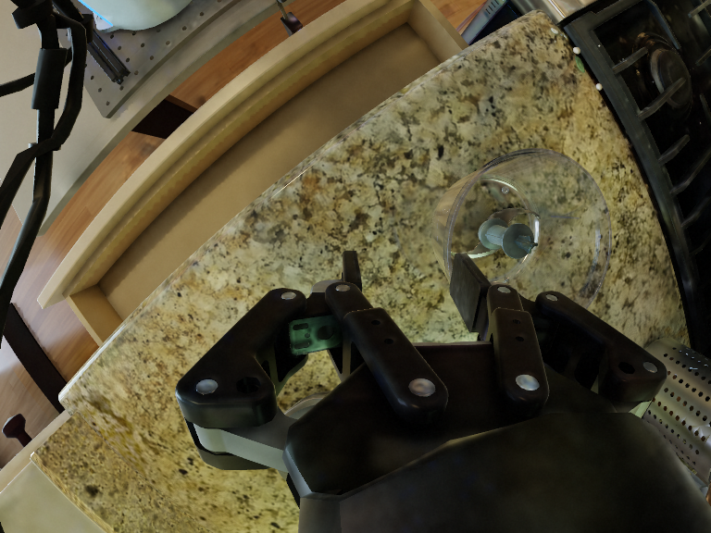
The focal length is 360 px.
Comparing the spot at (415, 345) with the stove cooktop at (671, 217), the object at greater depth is the stove cooktop at (671, 217).
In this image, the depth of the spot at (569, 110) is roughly 30.1cm.
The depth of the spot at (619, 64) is 26.8cm.
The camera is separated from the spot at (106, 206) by 34.8cm.
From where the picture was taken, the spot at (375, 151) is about 30.7cm away.
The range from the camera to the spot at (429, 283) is 33.2cm.
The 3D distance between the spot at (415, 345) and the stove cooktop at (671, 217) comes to 42.3cm.
